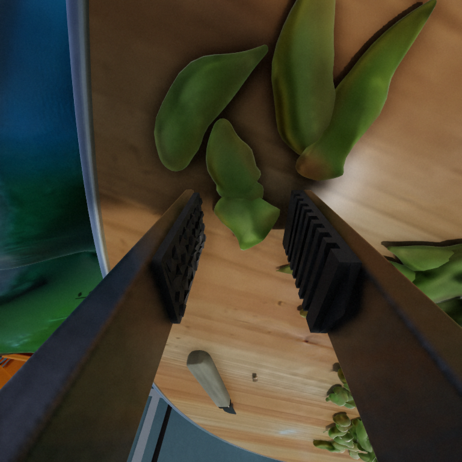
### Is pixel (59, 292) less than 20 centimeters from the gripper's fingertips? True or false?
false

### To center the gripper on pixel (91, 233), go left or right?
left

### How far in front of the tool tip does pixel (91, 233) sit along the approach axis, ignoring sideways offset in centimeters?
10.0 centimeters

### I need to know whether pixel (58, 5) is less than 30 centimeters from the hand's fingertips. True or false?
true

